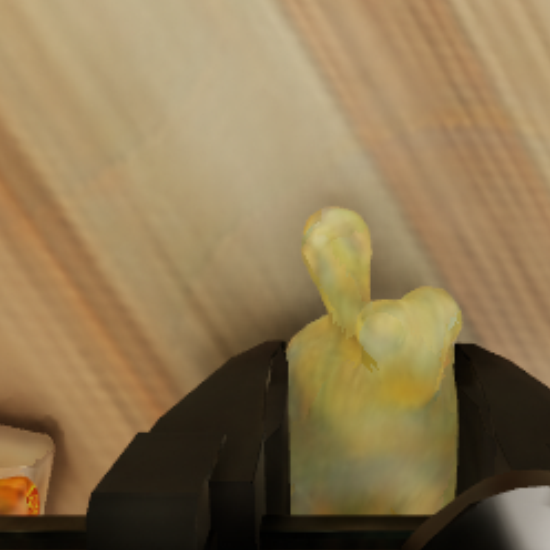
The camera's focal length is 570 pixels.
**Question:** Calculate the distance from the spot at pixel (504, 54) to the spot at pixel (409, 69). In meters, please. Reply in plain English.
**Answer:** Estimated: 0.020 m.

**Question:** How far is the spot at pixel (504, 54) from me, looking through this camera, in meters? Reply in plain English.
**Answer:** I'd say 0.108 m.

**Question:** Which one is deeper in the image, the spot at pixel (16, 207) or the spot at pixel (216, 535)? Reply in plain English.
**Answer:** Looks like the spot at pixel (16, 207).

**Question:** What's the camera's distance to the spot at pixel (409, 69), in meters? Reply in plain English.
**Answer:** Close to 0.111 m.

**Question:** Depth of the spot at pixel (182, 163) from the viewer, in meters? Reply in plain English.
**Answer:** Estimated at 0.120 m.

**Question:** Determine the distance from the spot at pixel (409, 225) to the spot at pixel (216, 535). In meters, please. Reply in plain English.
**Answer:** Roughly 0.074 m.

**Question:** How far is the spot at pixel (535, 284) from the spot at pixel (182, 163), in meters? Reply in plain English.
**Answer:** Around 0.080 m, point to point.

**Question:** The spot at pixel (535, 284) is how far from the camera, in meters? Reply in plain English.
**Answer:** Around 0.117 m.

